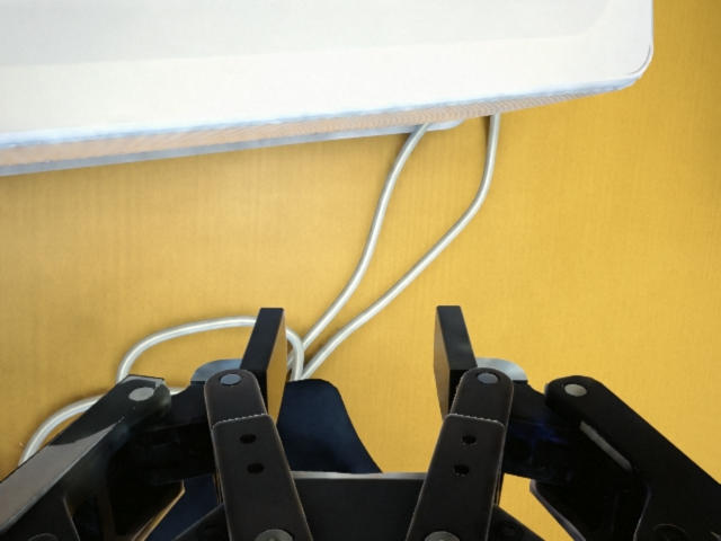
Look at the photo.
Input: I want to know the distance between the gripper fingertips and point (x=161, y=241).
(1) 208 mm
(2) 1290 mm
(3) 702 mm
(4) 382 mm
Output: (1) 208 mm
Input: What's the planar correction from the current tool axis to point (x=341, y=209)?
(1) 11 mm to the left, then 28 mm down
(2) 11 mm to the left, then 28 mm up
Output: (1) 11 mm to the left, then 28 mm down
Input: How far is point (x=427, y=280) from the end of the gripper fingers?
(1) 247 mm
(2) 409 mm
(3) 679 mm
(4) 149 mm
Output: (1) 247 mm
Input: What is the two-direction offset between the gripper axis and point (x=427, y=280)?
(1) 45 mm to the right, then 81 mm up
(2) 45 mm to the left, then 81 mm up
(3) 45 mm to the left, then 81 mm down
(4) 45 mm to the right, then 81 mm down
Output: (4) 45 mm to the right, then 81 mm down
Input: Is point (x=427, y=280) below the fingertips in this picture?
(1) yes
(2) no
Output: (2) no
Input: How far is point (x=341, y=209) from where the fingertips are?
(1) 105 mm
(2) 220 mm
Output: (2) 220 mm
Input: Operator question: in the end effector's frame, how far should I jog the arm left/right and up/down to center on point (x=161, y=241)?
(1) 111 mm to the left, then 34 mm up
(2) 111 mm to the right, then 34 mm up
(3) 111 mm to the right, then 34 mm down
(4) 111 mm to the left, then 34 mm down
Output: (4) 111 mm to the left, then 34 mm down
